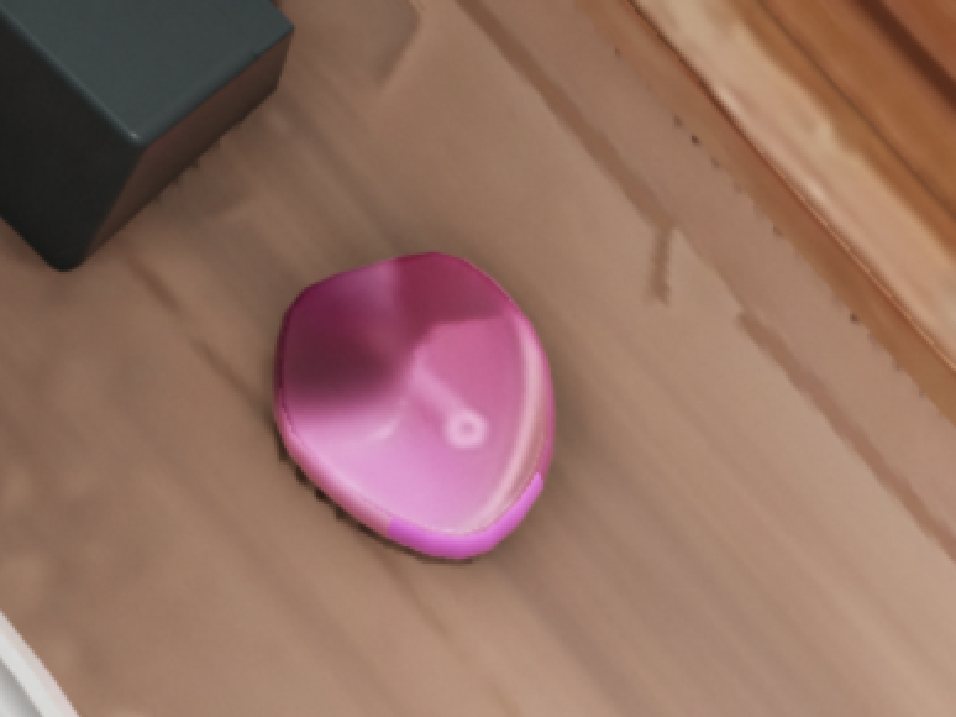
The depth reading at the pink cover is 19.0 in.
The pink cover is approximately 1.7 in in width.
